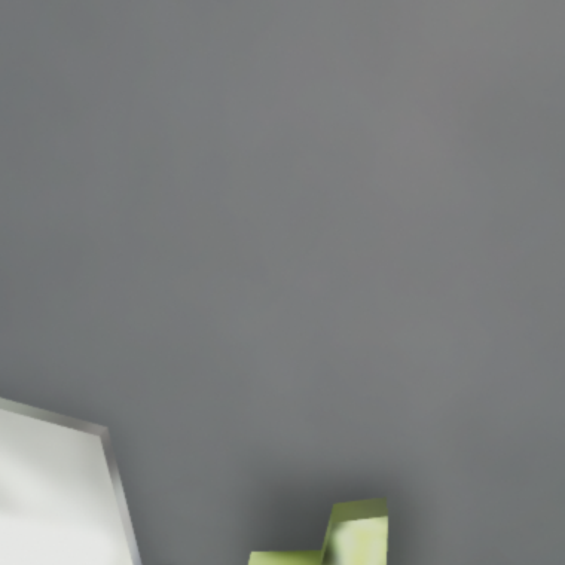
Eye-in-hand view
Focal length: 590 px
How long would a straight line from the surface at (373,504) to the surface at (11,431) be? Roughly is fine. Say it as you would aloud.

six centimetres

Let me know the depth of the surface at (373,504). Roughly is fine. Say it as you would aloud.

nine centimetres

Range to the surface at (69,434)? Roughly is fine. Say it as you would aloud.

ten centimetres

